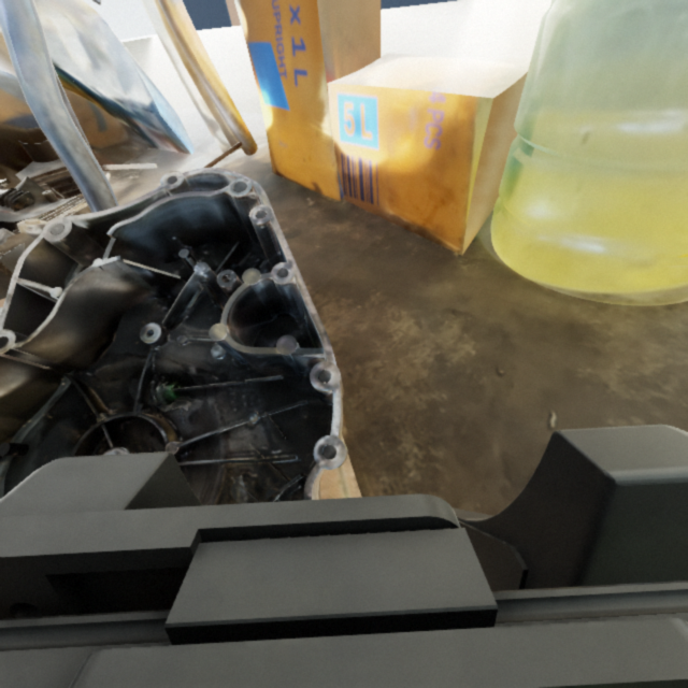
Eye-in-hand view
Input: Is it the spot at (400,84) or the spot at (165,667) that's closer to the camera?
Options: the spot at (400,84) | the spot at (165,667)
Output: the spot at (165,667)
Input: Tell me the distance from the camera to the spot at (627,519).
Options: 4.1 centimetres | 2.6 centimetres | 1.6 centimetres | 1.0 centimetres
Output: 4.1 centimetres
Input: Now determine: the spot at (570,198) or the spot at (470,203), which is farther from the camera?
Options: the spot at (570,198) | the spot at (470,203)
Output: the spot at (470,203)
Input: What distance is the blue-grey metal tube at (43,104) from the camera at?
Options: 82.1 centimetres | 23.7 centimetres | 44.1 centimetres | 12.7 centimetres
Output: 44.1 centimetres
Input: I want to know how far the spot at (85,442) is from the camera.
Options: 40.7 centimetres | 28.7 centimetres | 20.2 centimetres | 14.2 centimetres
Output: 28.7 centimetres
